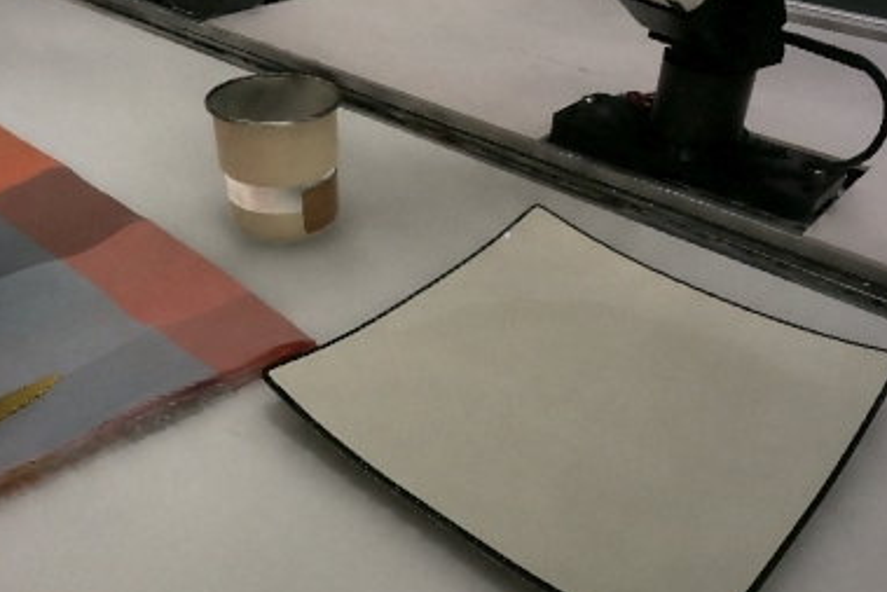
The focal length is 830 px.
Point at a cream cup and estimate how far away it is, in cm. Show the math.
Pixel: (296, 111)
Endpoints: (272, 73), (272, 241)
Span in pixels = 241 - 73 = 168 px
Real span ≈ 10.6 cm
Distance from the camera = focal length · real span / span in pixels = 830 · 10.6 / 168 = 52.4 cm
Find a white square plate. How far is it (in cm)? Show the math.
Pixel: (619, 396)
Endpoints: (418, 290), (806, 523)
Span in pixels = √((806 - 418)² + (523 - 290)²) = 453 px
Real span ≈ 21.7 cm
Distance from the camera = focal length · real span / span in pixels = 830 · 21.7 / 453 = 39.8 cm
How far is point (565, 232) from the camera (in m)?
0.484
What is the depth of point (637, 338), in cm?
42.7
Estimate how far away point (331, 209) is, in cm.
51.2
